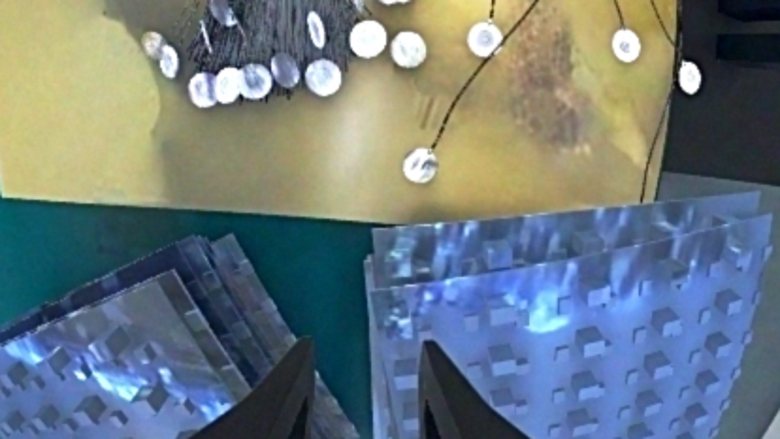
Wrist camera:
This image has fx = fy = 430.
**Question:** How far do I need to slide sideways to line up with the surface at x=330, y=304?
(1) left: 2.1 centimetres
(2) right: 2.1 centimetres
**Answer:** (1)

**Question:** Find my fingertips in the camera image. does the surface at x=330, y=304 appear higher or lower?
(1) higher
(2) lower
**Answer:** (1)

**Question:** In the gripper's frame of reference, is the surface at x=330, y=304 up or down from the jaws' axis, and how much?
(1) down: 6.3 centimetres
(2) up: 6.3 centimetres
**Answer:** (1)

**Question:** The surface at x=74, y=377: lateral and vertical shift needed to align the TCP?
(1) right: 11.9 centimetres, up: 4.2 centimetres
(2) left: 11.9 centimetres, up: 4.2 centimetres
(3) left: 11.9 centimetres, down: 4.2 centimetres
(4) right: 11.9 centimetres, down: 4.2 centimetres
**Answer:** (3)

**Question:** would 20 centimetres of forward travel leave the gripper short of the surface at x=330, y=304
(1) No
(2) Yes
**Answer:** (1)

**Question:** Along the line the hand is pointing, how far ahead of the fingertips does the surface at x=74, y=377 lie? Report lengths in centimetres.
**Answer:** 1.3 centimetres

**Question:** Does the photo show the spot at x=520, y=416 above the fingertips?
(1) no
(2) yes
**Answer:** (1)

